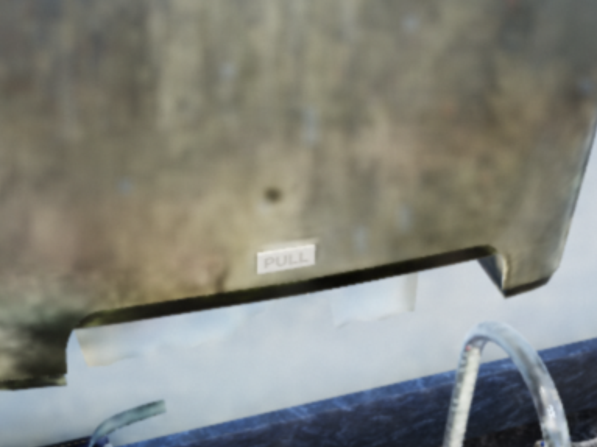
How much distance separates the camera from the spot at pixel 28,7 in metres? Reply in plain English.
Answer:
I'd estimate 0.270m.
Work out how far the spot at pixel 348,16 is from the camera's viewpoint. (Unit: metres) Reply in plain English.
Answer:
The camera is 0.300m from the spot at pixel 348,16.
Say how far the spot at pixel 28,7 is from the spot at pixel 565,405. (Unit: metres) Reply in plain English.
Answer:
I'd say 0.776m.
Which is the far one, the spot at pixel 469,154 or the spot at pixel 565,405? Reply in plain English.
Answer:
The more distant is the spot at pixel 565,405.
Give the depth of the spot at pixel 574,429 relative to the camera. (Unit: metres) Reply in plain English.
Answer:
Roughly 0.887m.
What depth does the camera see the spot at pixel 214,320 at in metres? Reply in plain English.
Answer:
The depth is 0.453m.
